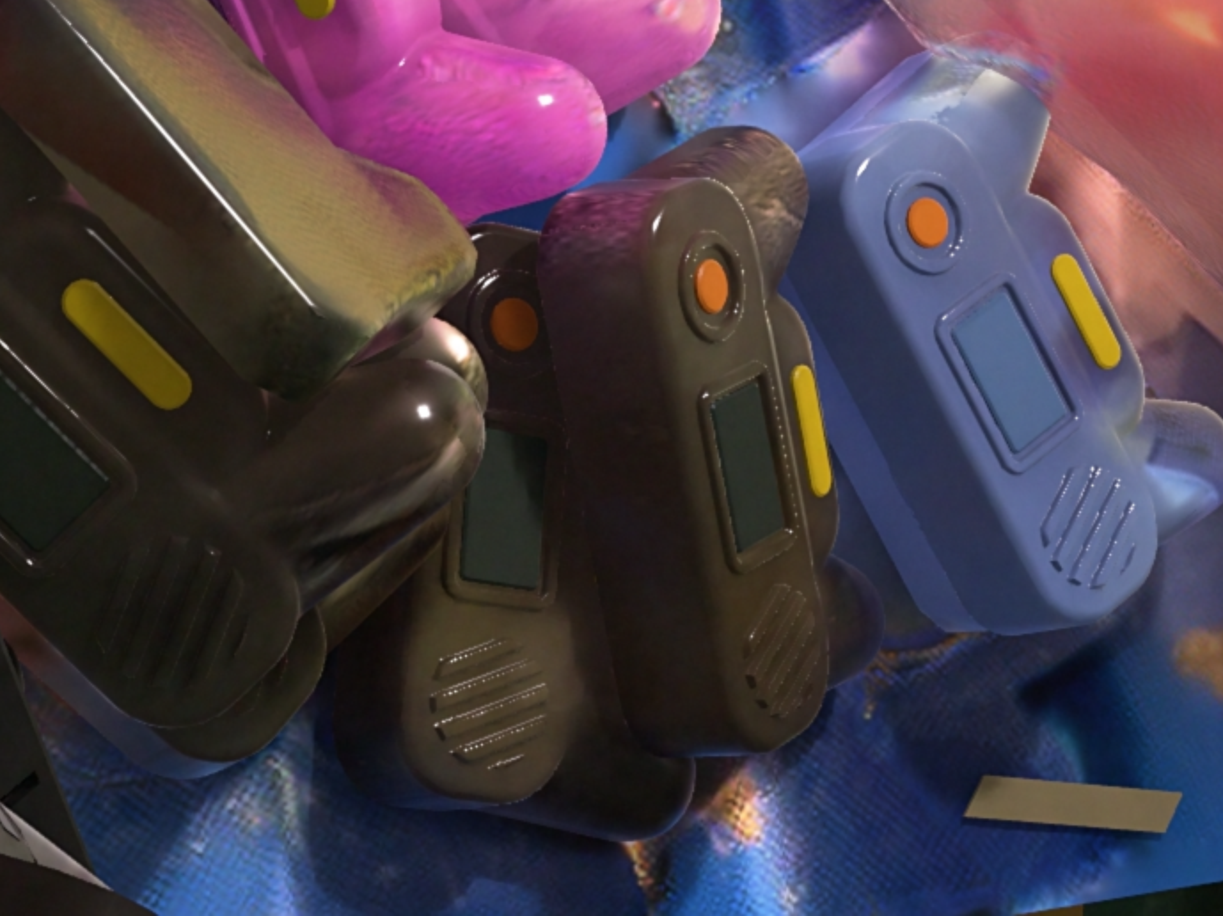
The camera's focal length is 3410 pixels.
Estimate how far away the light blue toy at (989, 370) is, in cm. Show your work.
Physical size ≈ 11.5 cm
Edge pixels: (843, 113), (1121, 602)
Size in the image = √((1121 − 843)² + (602 − 113)²) = 562 px
Distance from the camera = focal length × physical size ÷ size in the image = 3410 × 11.5 ÷ 562 = 69.8 cm
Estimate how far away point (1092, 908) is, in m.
1.36
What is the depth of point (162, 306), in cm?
54.4
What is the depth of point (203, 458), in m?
0.55
